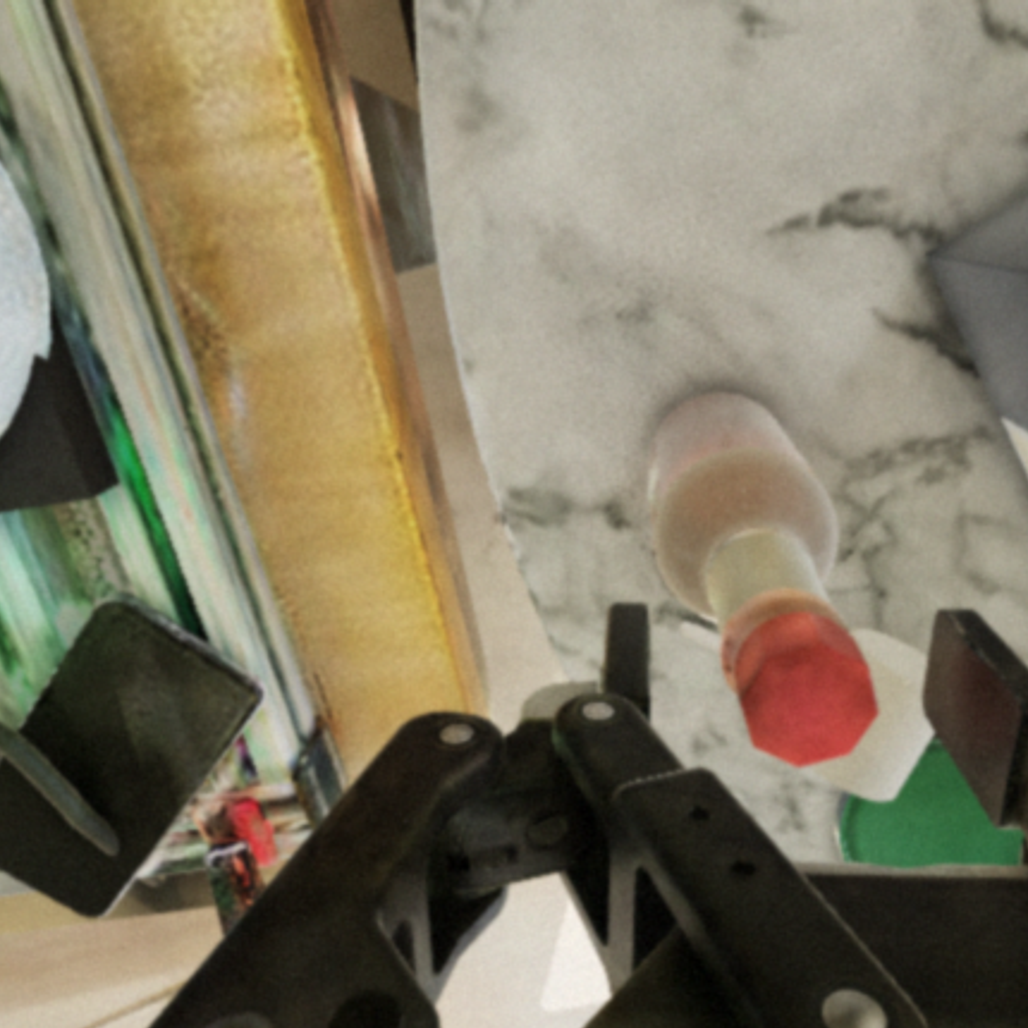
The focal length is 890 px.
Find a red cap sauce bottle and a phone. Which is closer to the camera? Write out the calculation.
Red cap sauce bottle: at (739, 553), depth ≈ 20.1 cm
Phone: at (115, 737), depth ≈ 35.4 cm
Depths: 20.1 < 35.4
Closer: red cap sauce bottle
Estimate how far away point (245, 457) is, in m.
0.36
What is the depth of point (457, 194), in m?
0.29
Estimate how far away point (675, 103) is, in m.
0.28
